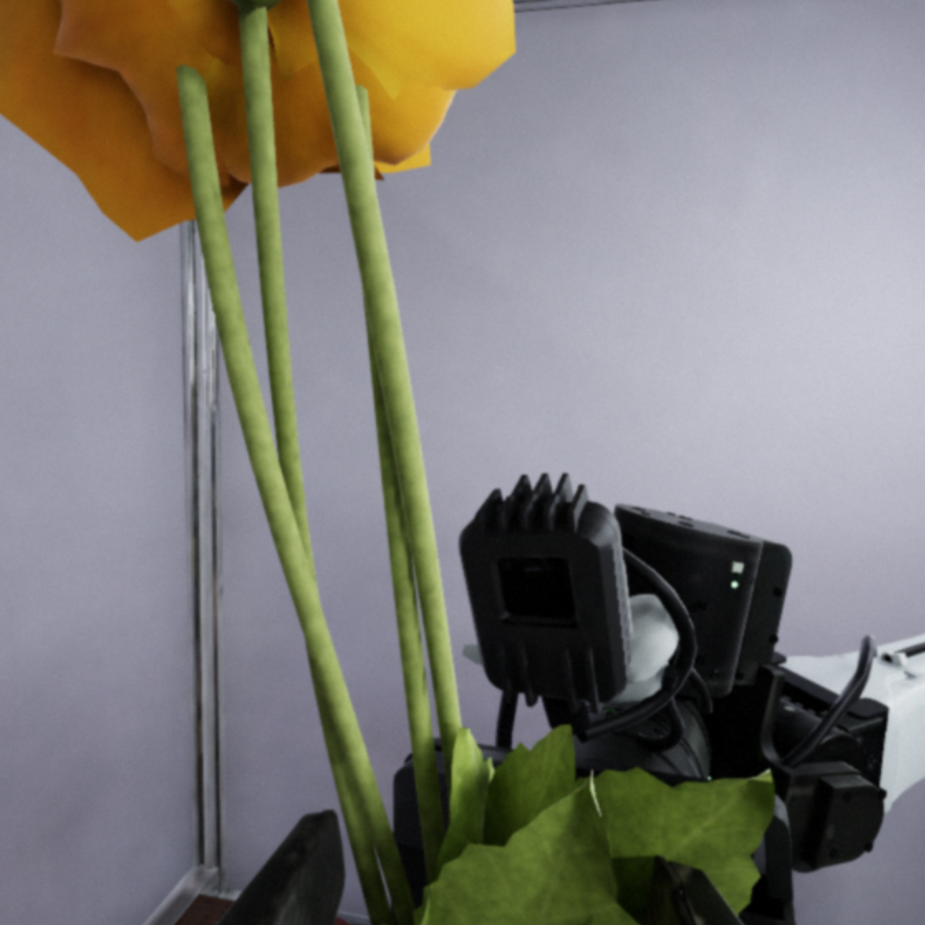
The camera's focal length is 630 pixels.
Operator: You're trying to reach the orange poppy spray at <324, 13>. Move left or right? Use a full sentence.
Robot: The orange poppy spray lies to the gripper's left.
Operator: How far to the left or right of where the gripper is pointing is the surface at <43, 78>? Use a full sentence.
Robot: To line the gripper up with the surface at <43, 78>, it needs to move 5.8 cm left.
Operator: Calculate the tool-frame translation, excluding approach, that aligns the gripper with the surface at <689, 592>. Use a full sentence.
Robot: To center the surface at <689, 592> on the tool axis, the gripper moves 6.9 cm right and 4.0 cm down.
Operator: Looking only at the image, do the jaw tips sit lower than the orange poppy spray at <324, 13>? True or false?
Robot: True.
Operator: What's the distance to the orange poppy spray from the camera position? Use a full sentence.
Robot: The estimated depth of the orange poppy spray from the camera is 5.9 cm.
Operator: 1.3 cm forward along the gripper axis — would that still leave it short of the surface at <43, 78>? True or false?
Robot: True
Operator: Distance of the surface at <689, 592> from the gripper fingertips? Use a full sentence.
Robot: From the end effector fingertips to the surface at <689, 592> it is 14.8 cm.
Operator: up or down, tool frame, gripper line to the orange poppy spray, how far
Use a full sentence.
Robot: In the eye-in-hand camera, the up/down gap between the gripper's aim and the orange poppy spray is 10.3 cm up.
